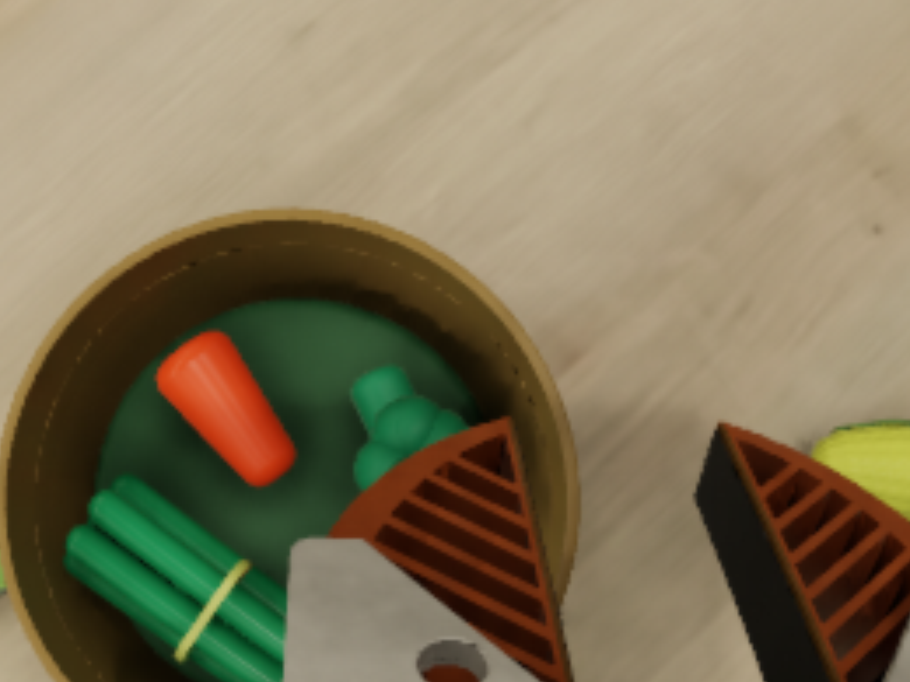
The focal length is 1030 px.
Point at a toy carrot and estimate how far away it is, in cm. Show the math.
Position in the image: (215, 368)
Endpoints: (179, 349), (290, 466)
Size in pixels = √((290 − 179)² + (466 − 349)²) = 161 px
True size ≈ 3.9 cm
Depth = focal length × true size / size in pixels = 1030 × 3.9 / 161 = 25.0 cm
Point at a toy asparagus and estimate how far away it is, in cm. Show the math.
Position in the image: (166, 599)
Endpoints: (161, 639), (230, 549)
Size in pixels = √((230 − 161)² + (639 − 549)²) = 113 px
True size ≈ 2.9 cm
Depth = focal length × true size / size in pixels = 1030 × 2.9 / 113 = 26.4 cm
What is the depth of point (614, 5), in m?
0.326
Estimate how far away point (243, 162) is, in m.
0.329
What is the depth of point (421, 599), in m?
0.143
